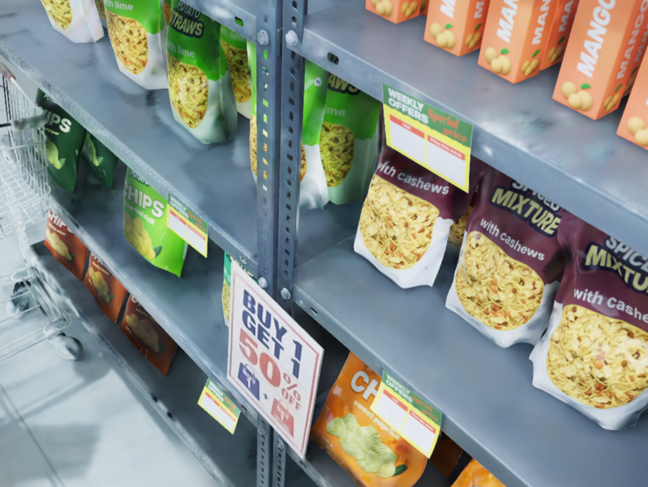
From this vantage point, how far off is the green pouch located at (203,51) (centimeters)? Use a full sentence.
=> The green pouch located at (203,51) has a depth from the camera of 126.4 cm.
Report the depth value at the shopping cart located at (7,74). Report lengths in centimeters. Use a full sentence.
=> In this image, the depth of the shopping cart located at (7,74) is roughly 168.1 cm.
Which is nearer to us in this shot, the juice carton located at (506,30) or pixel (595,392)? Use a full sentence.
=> Comparing how far the juice carton located at (506,30) and pixel (595,392) are from the camera, the nearer is the juice carton located at (506,30).
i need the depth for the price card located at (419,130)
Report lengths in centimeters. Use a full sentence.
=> In this image, the depth of the price card located at (419,130) is roughly 70.6 cm.
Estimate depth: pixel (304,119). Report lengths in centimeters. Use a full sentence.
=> Pixel (304,119) appears at a camera distance of 110.7 cm.
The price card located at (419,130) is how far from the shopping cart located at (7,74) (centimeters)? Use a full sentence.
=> Between the shopping cart located at (7,74) and the price card located at (419,130), the distance is 129.6 cm.
